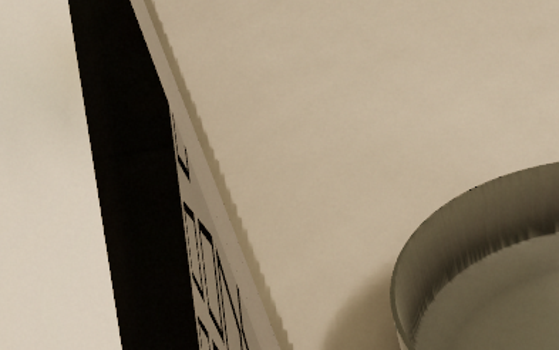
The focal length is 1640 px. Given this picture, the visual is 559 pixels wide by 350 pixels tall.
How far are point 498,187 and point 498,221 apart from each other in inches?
0.64

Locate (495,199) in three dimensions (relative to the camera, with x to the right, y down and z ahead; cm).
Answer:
(9.7, 1.1, 73.1)

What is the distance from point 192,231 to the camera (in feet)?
3.49

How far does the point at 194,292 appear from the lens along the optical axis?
3.704ft

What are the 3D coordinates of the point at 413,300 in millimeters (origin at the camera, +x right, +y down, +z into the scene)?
(56, 53, 692)

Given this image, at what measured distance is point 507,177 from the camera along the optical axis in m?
0.73

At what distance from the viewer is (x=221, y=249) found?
0.93 m

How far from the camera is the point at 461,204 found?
719mm

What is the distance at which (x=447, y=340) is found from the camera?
0.70 metres

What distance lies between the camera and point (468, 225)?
725 millimetres

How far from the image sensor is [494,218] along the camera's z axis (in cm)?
73.3

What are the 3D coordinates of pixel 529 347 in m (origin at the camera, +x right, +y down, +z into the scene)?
(0.106, 0.074, 0.694)

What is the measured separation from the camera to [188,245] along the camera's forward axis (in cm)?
110.8
